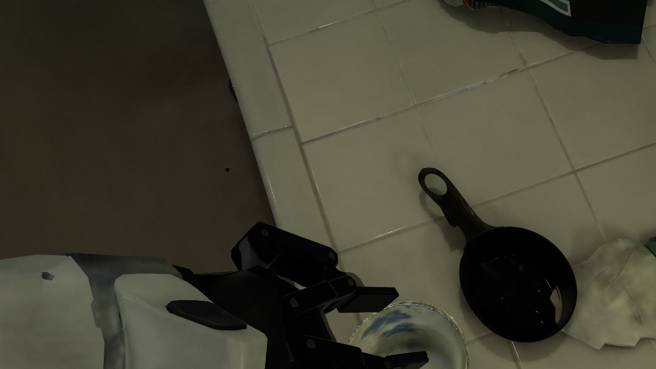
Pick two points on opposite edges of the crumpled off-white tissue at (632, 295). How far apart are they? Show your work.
Physical size ≈ 8.4 cm
Edges: (626, 239), (637, 342)
Size in the image = √((637 - 626)² + (342 - 239)²) = 104 px
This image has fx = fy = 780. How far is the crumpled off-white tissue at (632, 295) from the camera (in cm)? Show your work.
Depth = focal length × physical size / size in the image = 780 × 8.4 / 104 = 63.0 cm
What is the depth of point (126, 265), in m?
0.324
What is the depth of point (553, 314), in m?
0.646
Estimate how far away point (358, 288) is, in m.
0.467
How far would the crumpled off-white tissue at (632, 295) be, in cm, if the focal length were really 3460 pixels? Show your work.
Depth = focal length × physical size / size in the image = 3460 × 8.4 / 104 = 279.5 cm
